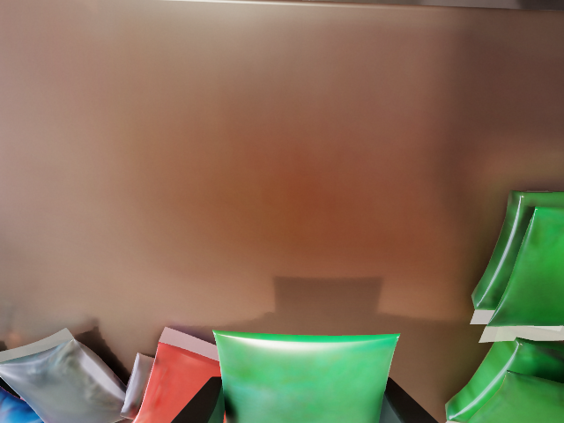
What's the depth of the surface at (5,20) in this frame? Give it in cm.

The surface at (5,20) sits about 14 centimetres away.

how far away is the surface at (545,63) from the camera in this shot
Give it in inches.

6 inches, roughly.

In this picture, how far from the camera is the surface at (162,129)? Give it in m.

About 0.15 metres.

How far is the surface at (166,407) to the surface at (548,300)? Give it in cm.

Best guess: 18 centimetres.

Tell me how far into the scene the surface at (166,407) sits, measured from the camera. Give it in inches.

Approximately 8 inches.

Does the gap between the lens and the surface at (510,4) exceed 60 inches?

no

